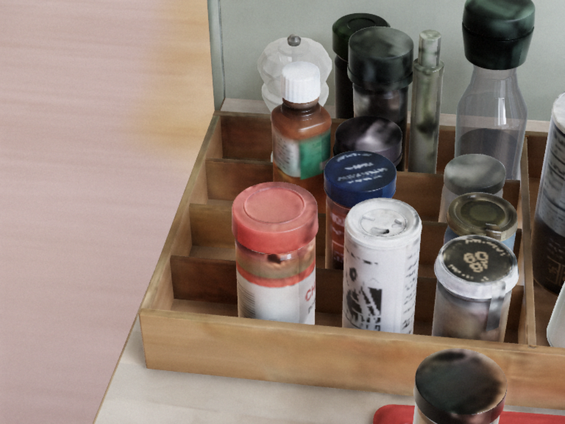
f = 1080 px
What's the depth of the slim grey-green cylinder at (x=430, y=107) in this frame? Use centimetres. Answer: 84 cm from the camera.
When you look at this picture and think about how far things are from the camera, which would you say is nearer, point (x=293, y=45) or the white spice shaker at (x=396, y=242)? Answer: The nearer one is the white spice shaker at (x=396, y=242).
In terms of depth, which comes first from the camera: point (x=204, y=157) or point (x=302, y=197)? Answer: Point (x=302, y=197) is in front.
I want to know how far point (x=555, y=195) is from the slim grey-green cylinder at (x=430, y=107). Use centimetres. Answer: Close to 13 cm.
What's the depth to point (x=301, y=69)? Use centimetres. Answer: It's roughly 78 cm from the lens.
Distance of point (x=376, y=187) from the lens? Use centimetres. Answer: Somewhere near 73 cm.
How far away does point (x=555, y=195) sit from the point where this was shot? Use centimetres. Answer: I'd say 76 cm.
